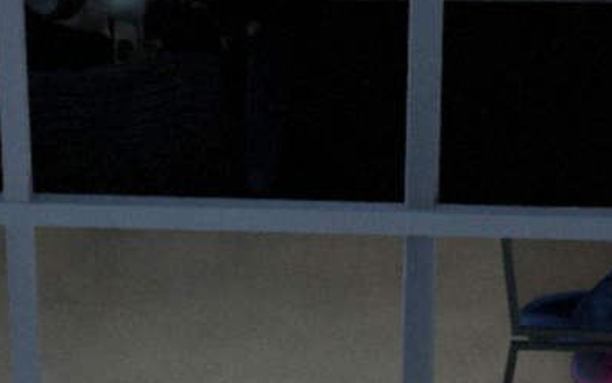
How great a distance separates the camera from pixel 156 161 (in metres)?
4.002

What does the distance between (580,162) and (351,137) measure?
390 mm

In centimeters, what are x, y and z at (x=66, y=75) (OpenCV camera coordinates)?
(-29.6, -14.3, 381.5)

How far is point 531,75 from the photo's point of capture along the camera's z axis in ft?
17.830

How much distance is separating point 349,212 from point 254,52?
1137 millimetres

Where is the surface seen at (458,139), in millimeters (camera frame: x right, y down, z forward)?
(259, -89, 5263)

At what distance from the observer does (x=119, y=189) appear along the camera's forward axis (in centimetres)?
401.8

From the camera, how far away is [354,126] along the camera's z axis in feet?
17.370

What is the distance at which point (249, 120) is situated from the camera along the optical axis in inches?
157.98

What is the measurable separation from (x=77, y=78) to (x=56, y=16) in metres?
0.277

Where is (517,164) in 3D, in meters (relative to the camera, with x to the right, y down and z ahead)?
(0.355, -0.046, 5.202)

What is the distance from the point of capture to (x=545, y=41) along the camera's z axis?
18.130ft

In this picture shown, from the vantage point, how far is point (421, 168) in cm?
295.1

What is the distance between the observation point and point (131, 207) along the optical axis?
2.980 meters

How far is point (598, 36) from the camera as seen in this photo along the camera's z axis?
553.9 centimetres
